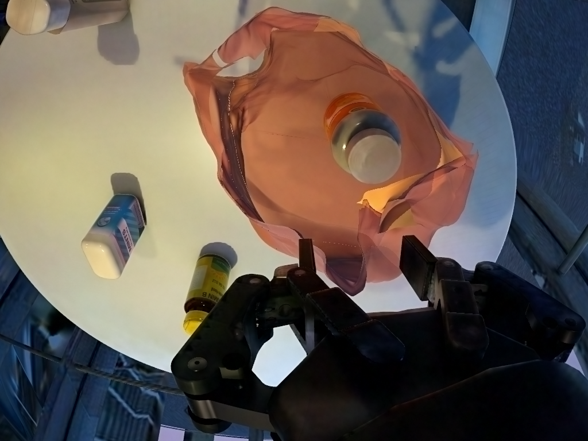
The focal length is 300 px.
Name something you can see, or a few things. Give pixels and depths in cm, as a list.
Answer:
- blue mint box (116, 232): 28.8 cm

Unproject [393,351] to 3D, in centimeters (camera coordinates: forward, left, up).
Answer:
(6.7, -2.4, -3.2)

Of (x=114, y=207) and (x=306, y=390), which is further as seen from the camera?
(x=114, y=207)

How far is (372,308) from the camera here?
0.483m

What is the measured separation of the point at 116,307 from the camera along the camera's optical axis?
1.636 feet

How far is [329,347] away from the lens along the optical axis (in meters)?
0.082

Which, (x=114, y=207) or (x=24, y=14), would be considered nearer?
(x=24, y=14)

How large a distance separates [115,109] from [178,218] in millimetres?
156

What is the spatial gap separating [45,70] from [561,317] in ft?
1.482

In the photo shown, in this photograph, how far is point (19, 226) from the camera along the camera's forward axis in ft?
1.220

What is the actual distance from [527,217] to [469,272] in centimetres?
109.8

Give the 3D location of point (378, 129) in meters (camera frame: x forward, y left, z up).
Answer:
(0.200, -0.059, 0.064)

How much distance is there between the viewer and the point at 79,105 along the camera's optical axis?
261mm

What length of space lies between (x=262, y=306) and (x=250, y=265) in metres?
0.306

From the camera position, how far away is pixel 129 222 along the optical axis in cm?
31.6

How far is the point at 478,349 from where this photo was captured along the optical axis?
0.063 m

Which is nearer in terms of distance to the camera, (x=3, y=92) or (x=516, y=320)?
(x=516, y=320)

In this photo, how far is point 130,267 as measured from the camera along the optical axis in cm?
42.4
